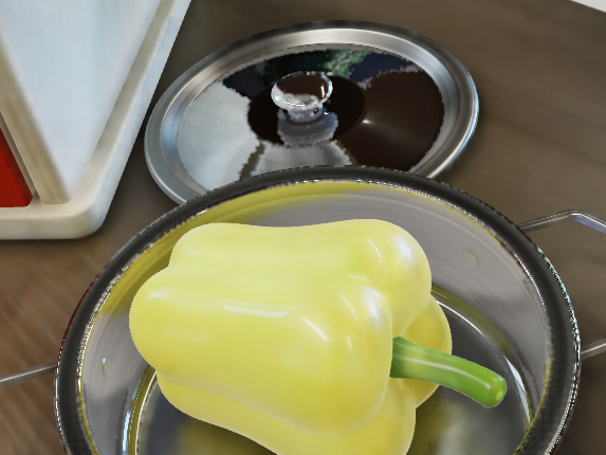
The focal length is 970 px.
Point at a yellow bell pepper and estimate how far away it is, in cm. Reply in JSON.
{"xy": [316, 299], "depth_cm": 17.0}
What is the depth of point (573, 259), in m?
0.226
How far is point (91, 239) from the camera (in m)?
0.268
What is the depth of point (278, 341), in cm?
17.0
